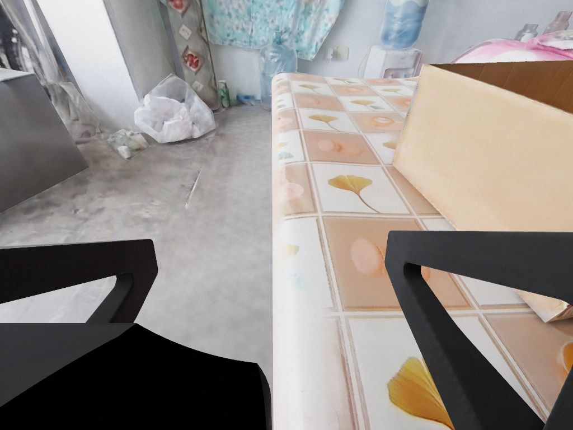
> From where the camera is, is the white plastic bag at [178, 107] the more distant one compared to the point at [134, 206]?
Yes
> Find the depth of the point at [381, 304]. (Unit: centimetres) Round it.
Depth: 18 centimetres.
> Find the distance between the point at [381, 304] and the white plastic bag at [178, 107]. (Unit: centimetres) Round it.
Somewhere around 150 centimetres.
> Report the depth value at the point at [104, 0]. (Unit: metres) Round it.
Maybe 1.16 metres.
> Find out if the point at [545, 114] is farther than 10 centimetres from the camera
Yes
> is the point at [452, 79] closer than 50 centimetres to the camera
Yes
